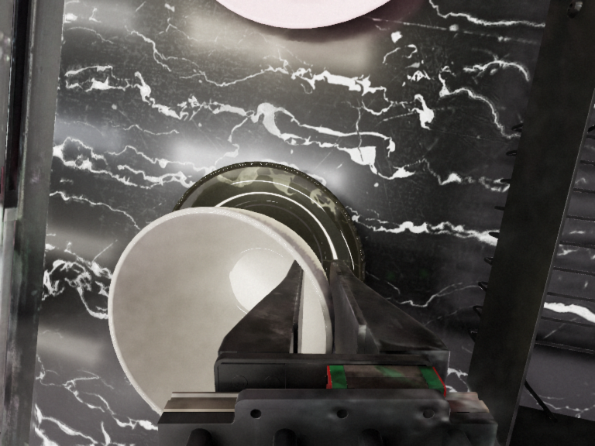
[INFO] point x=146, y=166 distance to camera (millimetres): 257
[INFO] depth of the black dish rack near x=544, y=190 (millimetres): 143
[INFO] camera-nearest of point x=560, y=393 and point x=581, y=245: point x=581, y=245
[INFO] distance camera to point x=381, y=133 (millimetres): 223
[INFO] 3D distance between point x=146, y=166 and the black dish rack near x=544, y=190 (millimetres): 261
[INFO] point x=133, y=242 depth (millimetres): 145
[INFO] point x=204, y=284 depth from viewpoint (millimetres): 205
